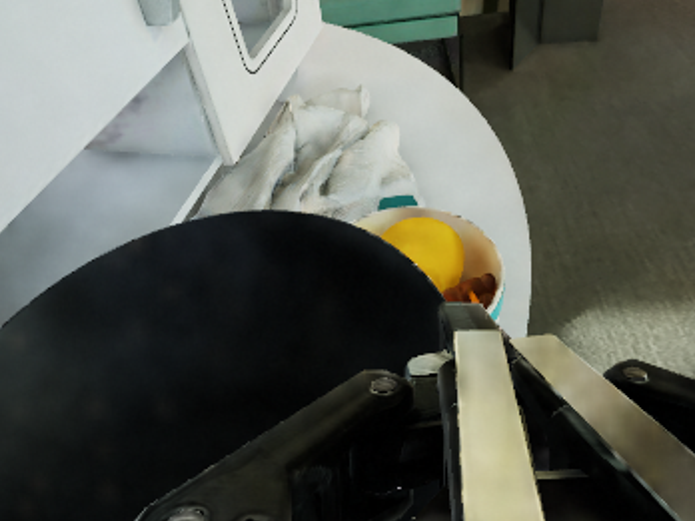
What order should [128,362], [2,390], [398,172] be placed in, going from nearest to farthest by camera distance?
[2,390], [128,362], [398,172]

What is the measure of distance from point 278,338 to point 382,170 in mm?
288

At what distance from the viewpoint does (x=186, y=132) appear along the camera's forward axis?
1.554ft

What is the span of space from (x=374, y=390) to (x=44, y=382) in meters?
0.159

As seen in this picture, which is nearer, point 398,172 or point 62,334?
point 62,334

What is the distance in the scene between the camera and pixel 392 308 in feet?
0.701

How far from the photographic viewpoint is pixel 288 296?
245 mm

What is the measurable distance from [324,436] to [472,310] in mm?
70

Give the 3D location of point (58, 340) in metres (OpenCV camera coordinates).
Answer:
(-0.108, 0.030, 0.228)

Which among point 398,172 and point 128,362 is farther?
point 398,172

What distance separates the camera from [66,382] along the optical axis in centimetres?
23.1

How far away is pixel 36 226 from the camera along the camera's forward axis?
45.2 cm

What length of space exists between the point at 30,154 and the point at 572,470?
0.941 feet

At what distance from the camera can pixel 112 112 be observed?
0.346 meters

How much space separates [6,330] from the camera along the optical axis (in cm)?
21.3

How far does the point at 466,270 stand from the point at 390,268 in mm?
254

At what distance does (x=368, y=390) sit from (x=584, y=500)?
44 millimetres

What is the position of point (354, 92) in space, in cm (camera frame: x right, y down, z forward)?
(0.7, -17.1, 60.6)

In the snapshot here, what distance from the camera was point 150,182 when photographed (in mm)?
472

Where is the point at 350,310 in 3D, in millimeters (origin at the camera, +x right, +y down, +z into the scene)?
(1, 19, 232)

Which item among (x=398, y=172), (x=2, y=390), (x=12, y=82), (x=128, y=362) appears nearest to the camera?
(x=2, y=390)

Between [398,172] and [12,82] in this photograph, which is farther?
[398,172]

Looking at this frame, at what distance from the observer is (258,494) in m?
0.090
